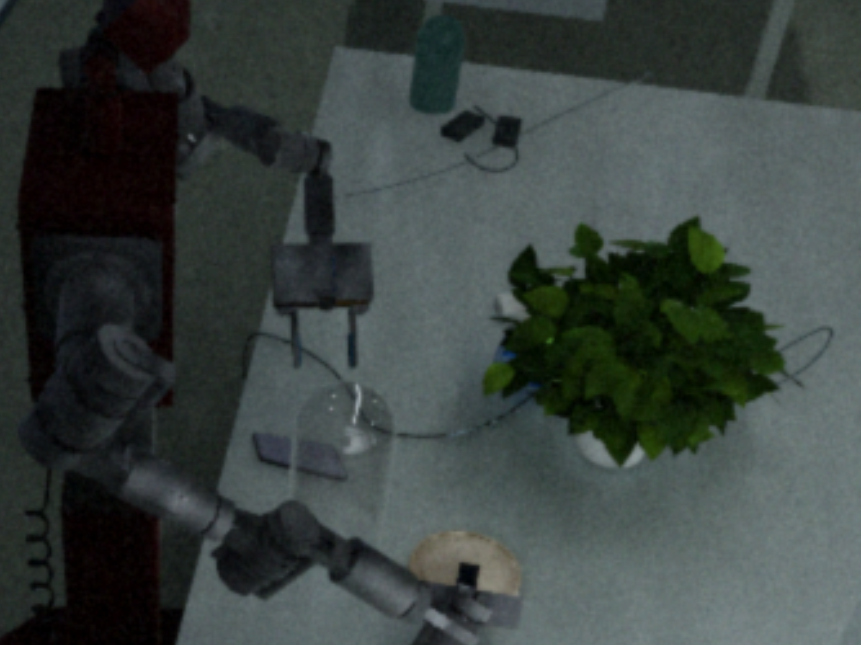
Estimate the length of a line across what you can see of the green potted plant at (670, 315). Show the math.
Actual size ≈ 37.8 cm
Edges: (536, 393), (749, 270)
Size in the image = sqrt((749 - 536)^2 + (393 - 270)^2) = 246 px
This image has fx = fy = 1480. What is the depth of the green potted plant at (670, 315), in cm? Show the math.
Distance = focal length * actual size / size in the image = 1480 * 37.8 / 246 = 227.4 cm
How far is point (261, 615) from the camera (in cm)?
208.0
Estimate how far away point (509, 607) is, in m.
1.913
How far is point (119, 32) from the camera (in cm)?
158.2
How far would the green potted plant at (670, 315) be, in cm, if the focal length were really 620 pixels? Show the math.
Distance = focal length * actual size / size in the image = 620 * 37.8 / 246 = 95.3 cm
